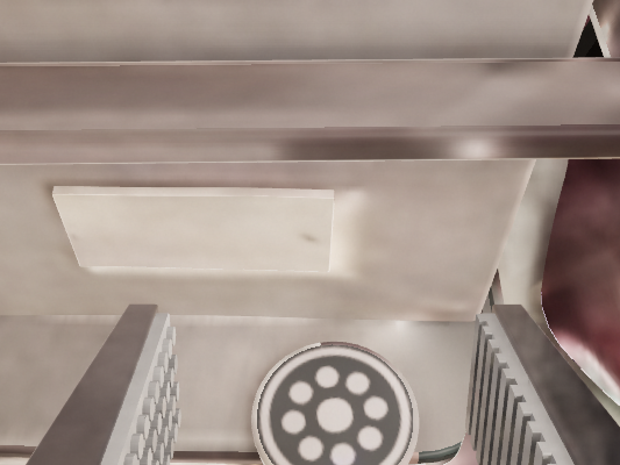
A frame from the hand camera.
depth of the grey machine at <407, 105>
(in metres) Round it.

Estimated at 0.11m.

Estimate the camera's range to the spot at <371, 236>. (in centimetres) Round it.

16cm, roughly.

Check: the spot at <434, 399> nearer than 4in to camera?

No.

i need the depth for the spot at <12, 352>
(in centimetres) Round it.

Close to 18cm.

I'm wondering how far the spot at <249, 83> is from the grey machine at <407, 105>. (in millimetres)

Roughly 23mm.

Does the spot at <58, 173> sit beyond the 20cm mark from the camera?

No.

